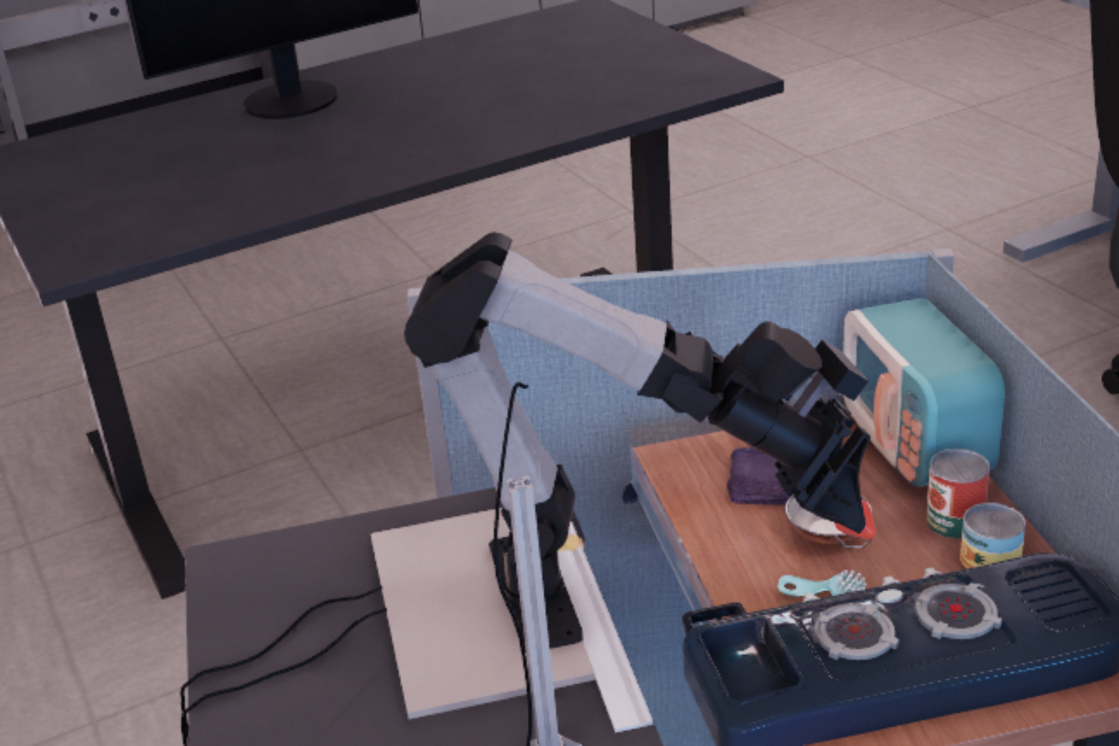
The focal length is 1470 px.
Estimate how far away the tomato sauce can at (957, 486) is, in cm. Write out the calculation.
True size ~ 10.3 cm
Edge pixels: (955, 538), (960, 449)
Apparent size = sqrt((960 - 955)**2 + (538 - 449)**2) = 89 px
Depth = focal length * true size / apparent size = 1470 * 10.3 / 89 = 170.1 cm
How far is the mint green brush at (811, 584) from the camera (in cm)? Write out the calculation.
True size ~ 9.4 cm
Edge pixels: (778, 588), (864, 580)
Apparent size = sqrt((864 - 778)**2 + (588 - 580)**2) = 86 px
Depth = focal length * true size / apparent size = 1470 * 9.4 / 86 = 160.7 cm
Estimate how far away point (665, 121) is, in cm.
286.9
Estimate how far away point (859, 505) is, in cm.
153.6
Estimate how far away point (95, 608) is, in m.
2.894
